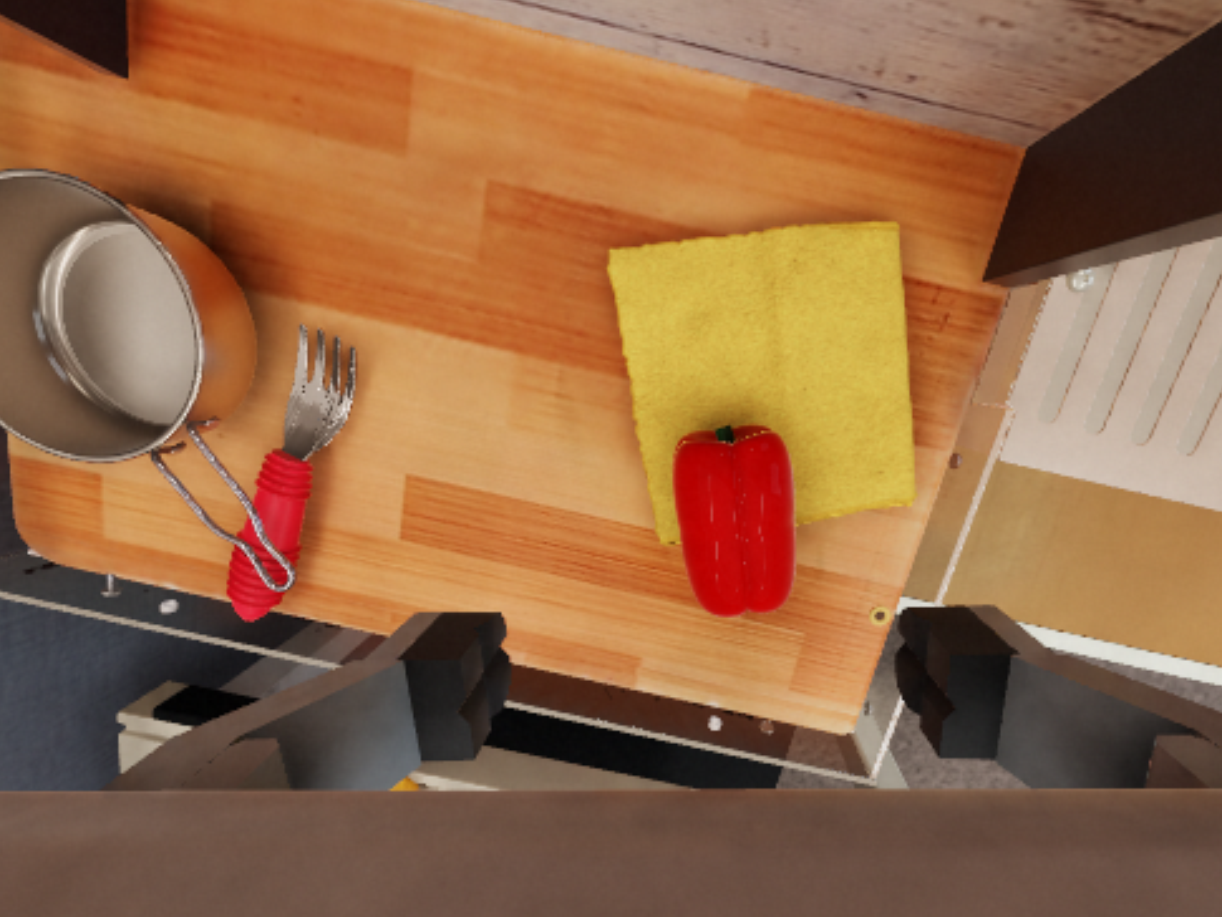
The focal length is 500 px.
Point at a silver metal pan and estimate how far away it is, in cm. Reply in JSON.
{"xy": [64, 273], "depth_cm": 20.6}
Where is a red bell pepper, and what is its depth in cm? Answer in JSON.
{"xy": [752, 520], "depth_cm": 16.9}
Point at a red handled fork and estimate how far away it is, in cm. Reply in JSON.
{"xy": [280, 492], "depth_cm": 20.8}
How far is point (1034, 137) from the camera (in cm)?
17.8
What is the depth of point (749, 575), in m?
0.17
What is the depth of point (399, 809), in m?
0.04
